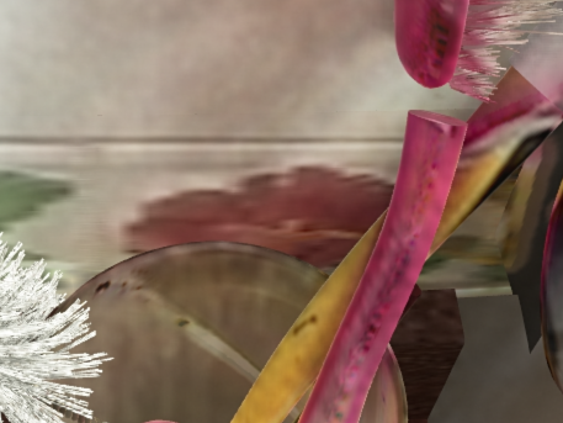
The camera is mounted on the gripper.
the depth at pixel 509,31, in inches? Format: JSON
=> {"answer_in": 9.5}
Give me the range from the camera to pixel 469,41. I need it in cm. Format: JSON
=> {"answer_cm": 23.7}
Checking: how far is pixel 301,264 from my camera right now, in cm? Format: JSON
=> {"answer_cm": 29.0}
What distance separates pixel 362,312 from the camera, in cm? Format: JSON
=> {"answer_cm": 26.0}
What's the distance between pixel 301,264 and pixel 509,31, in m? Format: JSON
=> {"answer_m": 0.084}
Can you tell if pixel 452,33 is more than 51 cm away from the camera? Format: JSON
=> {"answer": false}
